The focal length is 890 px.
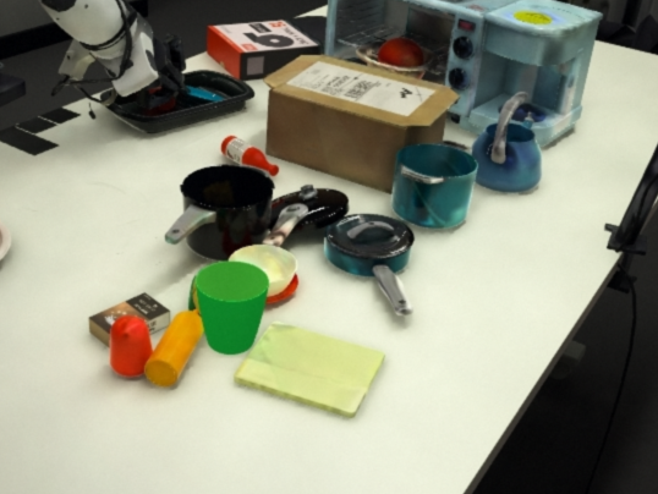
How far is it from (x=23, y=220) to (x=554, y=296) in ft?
2.264

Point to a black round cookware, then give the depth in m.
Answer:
[301, 209], 1.167 m

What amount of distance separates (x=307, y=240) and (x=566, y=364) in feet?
3.916

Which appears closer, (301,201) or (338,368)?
(338,368)

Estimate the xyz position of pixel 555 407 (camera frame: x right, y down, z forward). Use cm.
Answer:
(53.8, 38.1, 211.1)

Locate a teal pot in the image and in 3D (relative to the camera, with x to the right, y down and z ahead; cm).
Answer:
(443, 180), at (15.2, -8.9, 118.2)

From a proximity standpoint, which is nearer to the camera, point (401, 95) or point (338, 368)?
point (338, 368)

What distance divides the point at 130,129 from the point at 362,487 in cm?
82.2

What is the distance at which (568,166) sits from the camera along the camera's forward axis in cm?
144.4

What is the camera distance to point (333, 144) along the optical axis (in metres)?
1.321

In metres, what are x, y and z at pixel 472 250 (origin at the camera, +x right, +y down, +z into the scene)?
(0.193, 0.004, 1.193)

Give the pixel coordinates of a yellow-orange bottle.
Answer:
(174, 350)

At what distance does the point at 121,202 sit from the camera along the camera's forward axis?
48.40 inches

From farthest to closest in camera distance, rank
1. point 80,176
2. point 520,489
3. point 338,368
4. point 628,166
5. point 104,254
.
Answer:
point 520,489, point 628,166, point 80,176, point 104,254, point 338,368

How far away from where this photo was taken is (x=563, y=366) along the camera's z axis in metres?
2.171

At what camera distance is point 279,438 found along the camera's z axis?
2.824ft

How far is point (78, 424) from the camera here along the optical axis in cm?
85.6

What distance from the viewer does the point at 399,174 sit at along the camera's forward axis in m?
1.221

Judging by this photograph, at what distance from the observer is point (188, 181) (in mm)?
1132

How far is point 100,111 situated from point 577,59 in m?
0.795

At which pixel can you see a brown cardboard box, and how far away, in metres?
(395,113), 1.279 metres

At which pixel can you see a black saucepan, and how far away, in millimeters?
[215,209], 1069 millimeters

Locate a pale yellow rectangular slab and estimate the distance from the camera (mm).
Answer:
(289, 376), 928 mm
